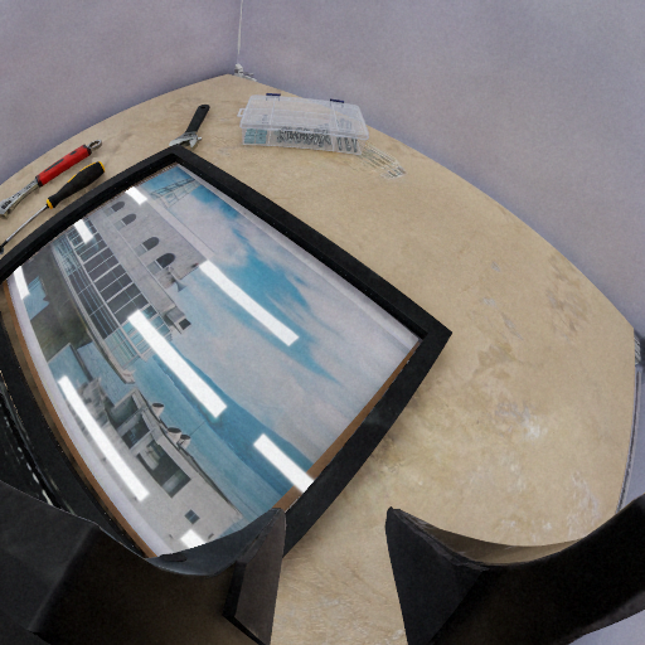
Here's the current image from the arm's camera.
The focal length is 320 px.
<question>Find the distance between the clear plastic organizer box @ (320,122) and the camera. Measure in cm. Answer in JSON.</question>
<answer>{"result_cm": 43.1}</answer>
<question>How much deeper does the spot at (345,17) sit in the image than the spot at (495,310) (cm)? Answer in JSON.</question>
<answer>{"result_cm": 5.7}</answer>
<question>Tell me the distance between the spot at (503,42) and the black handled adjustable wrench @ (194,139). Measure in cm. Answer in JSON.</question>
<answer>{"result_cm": 51.9}</answer>
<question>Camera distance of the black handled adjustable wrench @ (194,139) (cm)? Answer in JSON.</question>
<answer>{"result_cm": 41.6}</answer>
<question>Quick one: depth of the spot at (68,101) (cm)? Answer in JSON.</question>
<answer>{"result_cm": 37.1}</answer>
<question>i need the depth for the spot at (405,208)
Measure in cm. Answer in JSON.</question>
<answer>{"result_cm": 41.3}</answer>
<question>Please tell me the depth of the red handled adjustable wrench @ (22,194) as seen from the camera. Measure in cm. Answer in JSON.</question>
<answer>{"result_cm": 31.4}</answer>
